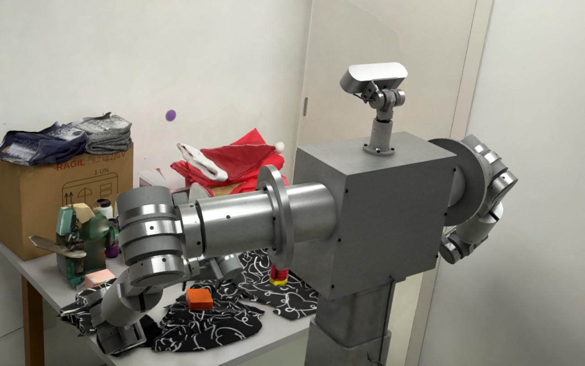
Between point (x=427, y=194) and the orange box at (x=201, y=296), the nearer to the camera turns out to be point (x=427, y=194).
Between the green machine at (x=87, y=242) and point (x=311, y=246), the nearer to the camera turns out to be point (x=311, y=246).
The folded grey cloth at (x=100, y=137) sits 236 cm from the camera.
